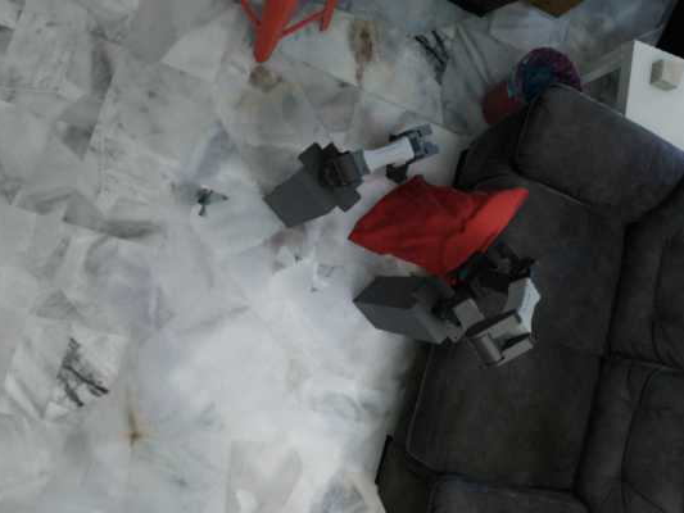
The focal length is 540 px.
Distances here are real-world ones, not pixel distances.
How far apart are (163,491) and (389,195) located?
1.28 metres

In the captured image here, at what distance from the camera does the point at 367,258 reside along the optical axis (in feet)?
6.67

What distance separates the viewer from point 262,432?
6.192 feet

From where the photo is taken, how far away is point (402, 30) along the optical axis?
2.11m

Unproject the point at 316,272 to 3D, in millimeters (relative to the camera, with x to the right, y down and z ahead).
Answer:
(-94, 58, 1968)

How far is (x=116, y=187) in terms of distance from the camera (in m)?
1.76

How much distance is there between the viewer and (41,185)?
5.563 ft

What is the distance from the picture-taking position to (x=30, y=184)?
1686mm

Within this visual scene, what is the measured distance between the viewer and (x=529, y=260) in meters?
1.45

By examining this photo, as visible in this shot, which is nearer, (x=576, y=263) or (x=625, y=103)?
(x=576, y=263)

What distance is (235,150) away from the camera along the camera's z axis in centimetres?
189.0

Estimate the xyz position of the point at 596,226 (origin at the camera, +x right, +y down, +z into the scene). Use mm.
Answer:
(850, -101, 1800)

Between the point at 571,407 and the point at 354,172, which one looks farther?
the point at 571,407

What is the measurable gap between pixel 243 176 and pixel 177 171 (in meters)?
0.22

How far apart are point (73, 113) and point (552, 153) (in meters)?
1.51

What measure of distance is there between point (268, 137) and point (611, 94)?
159.5cm
